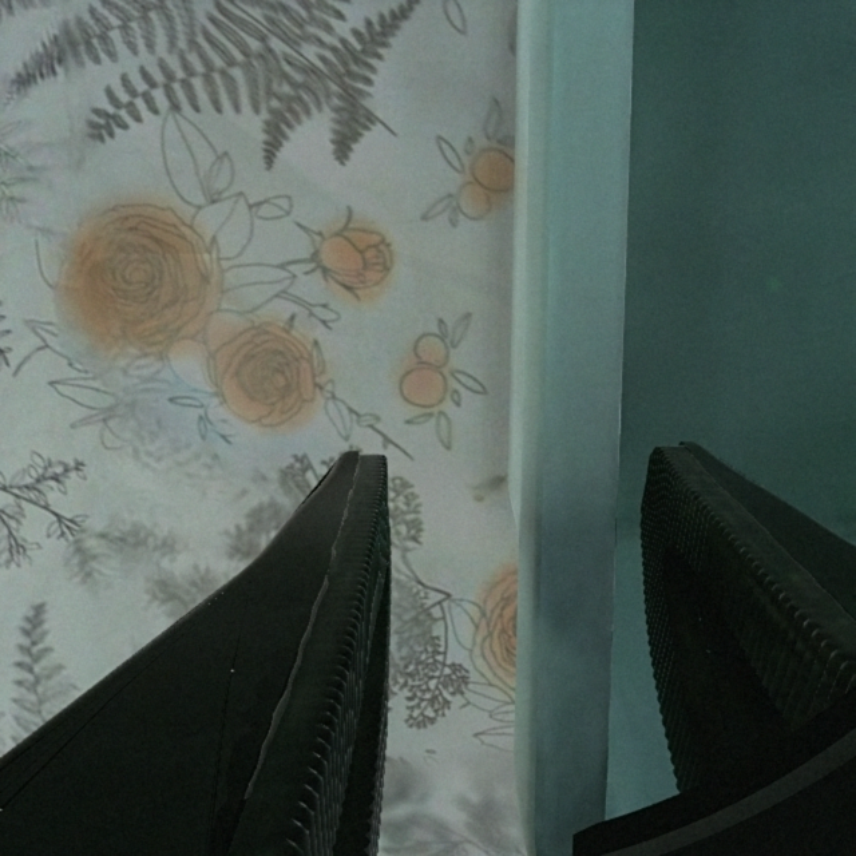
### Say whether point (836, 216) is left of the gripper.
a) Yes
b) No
b

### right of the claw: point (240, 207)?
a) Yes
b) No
b

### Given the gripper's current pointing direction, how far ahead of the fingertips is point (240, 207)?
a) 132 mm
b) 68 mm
a

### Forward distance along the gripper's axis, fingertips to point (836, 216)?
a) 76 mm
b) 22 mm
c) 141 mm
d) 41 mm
c

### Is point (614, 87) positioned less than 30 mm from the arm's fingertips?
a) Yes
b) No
b

